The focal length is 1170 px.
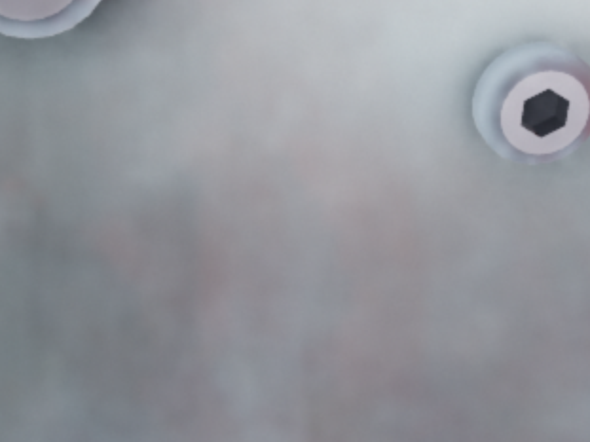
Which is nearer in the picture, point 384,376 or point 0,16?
point 0,16

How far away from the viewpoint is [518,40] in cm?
9.5

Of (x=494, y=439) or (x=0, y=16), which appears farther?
(x=494, y=439)

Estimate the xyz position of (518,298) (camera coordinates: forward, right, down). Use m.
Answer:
(0.104, 0.019, 0.007)

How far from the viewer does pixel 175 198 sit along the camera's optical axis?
0.097 metres

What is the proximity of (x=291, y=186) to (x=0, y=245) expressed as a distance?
0.025 meters

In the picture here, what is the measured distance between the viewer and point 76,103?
3.63 inches

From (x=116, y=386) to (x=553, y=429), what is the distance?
0.131 ft

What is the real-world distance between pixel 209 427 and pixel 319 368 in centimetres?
1.1

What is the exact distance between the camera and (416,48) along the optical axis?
0.094 meters

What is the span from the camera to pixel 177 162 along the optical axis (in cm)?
9.5

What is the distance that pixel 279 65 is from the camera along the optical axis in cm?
9.3

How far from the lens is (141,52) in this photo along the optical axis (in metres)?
0.091

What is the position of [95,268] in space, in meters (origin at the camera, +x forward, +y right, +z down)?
(0.099, -0.017, 0.004)

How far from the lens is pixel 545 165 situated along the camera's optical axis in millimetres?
99

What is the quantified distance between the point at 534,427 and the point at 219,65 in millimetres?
45

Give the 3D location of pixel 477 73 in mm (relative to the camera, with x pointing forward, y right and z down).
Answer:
(95, 14, -12)

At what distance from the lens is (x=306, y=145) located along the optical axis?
96 mm
